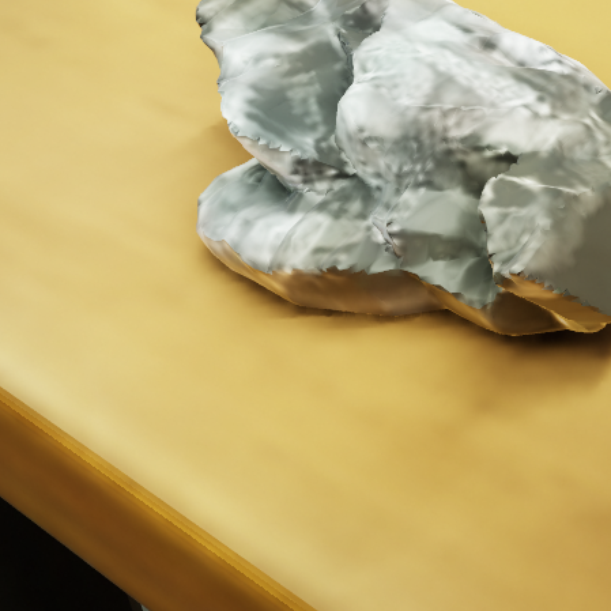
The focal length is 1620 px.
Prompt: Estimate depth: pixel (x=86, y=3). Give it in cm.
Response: 24.6 cm

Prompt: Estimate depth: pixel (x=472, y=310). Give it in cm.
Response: 17.8 cm

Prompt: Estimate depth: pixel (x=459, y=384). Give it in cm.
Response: 17.7 cm

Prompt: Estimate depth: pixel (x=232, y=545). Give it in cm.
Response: 16.5 cm

